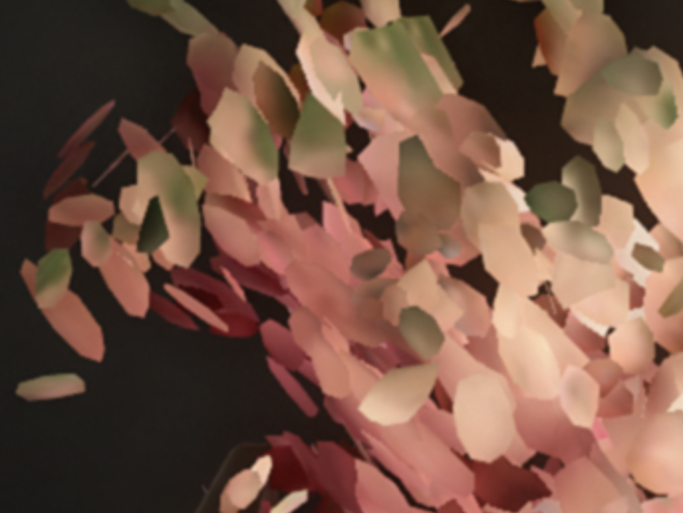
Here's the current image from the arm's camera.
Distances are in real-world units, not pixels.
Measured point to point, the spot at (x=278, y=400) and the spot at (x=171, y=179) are 2.6 inches apart.
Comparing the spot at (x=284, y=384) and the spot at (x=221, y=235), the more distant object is the spot at (x=284, y=384).
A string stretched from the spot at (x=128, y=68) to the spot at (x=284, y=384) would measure 1.5 inches.
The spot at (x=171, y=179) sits 3.7 inches from the camera.
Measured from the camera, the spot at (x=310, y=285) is 4.3 inches away.
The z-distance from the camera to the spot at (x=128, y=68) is 5.6 inches.
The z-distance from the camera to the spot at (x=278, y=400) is 6.1 inches.
